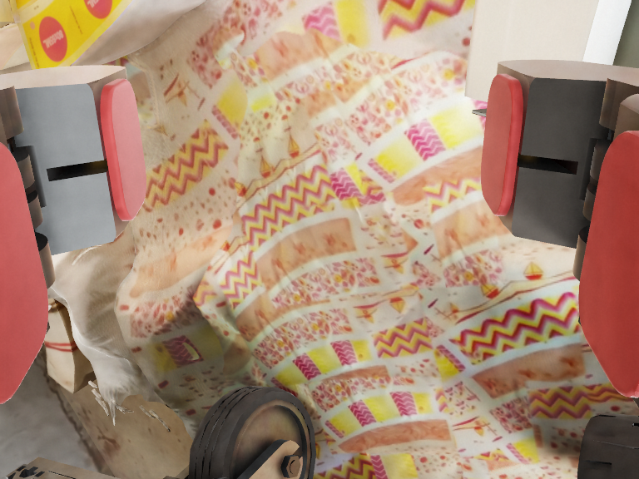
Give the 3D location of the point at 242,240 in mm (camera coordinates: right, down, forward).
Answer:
(-76, 1, 546)

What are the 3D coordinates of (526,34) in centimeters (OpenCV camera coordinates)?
(11.4, -11.3, 30.6)

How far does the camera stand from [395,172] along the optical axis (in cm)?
44.5

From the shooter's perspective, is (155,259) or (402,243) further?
(155,259)

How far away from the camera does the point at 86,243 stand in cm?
13.2

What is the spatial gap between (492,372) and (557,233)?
352 millimetres

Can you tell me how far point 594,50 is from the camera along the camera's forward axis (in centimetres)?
29.7

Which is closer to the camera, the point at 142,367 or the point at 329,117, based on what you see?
the point at 329,117

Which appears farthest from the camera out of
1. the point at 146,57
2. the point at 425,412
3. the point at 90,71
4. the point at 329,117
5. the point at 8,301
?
the point at 146,57

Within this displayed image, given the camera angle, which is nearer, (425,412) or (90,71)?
(90,71)

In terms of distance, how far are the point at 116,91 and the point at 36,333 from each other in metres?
0.068

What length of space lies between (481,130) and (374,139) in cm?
8.5

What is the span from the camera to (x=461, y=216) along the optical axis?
42.5cm

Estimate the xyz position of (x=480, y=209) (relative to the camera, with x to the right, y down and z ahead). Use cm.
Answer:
(12.1, -2.3, 41.4)

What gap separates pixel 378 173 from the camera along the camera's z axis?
454 millimetres

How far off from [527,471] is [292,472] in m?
0.205

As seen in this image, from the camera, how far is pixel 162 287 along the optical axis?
58.9 centimetres

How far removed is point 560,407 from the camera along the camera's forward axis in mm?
427

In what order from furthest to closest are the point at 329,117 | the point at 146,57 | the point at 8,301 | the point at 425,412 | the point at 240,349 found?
the point at 240,349 → the point at 146,57 → the point at 425,412 → the point at 329,117 → the point at 8,301

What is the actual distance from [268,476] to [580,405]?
0.268m

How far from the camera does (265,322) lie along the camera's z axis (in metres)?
0.558

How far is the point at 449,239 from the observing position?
436 mm

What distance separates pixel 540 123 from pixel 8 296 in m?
0.110
